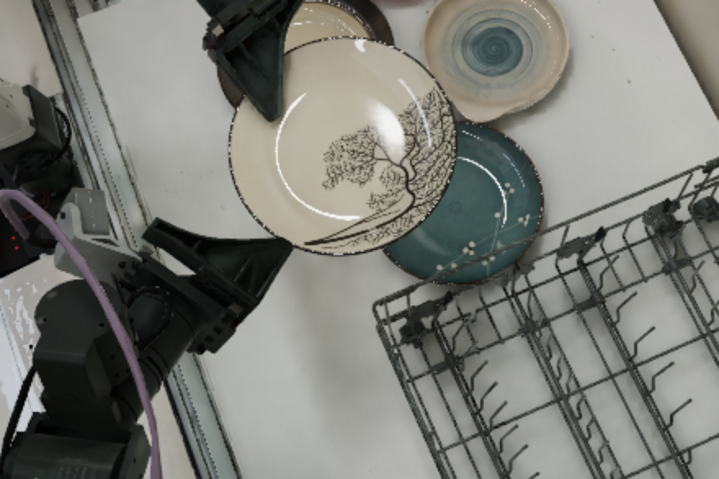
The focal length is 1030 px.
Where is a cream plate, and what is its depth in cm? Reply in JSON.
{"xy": [321, 182], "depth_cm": 96.7}
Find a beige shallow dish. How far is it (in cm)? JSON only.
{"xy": [499, 18], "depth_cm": 132.5}
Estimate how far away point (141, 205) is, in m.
1.304
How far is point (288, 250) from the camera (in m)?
0.841
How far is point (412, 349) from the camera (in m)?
1.224
